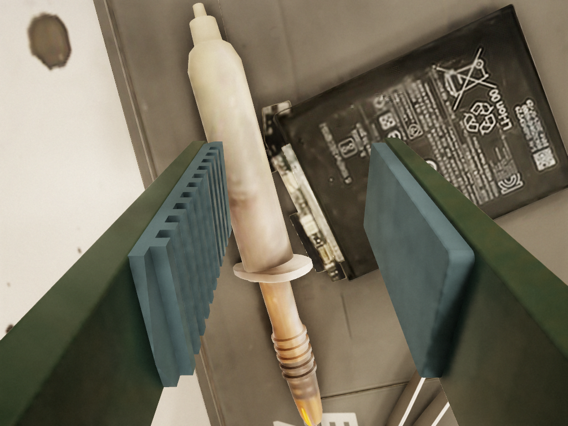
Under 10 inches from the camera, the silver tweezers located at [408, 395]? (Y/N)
Y.
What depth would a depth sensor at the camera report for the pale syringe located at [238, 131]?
4.3 inches.
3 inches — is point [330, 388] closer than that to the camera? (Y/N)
N.
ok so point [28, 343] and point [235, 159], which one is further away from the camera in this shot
Point [235, 159].
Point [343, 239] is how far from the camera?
4.9 inches.
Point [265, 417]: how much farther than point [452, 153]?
0.9 inches.
